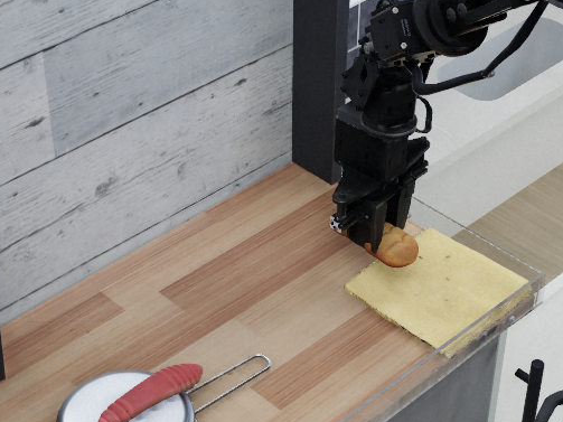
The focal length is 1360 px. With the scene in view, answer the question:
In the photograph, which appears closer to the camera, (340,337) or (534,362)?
(340,337)

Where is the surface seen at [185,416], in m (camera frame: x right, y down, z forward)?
(-0.062, 0.134, 0.887)

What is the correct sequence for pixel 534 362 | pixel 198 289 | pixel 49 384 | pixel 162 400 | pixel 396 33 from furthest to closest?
pixel 534 362 > pixel 198 289 > pixel 49 384 > pixel 162 400 > pixel 396 33

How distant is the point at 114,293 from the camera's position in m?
1.026

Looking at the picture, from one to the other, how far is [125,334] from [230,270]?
102mm

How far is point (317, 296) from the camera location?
3.364ft

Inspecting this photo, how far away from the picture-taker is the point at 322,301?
102.0 cm

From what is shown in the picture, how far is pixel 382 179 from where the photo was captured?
95.8 cm

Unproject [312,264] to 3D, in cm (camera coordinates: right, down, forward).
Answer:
(2.4, 4.2, 105.4)

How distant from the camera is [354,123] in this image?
0.951m

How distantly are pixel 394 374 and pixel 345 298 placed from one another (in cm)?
8.7

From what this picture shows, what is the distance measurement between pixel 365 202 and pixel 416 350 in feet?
0.375

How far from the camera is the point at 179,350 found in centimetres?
97.8

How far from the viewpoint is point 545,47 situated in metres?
1.375

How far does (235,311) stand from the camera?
101.1cm

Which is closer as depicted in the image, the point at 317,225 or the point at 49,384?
the point at 49,384

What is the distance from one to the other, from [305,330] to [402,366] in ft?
0.255

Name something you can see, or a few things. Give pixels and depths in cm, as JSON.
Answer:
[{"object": "orange-brown striped toy", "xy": [400, 253], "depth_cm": 98.9}]
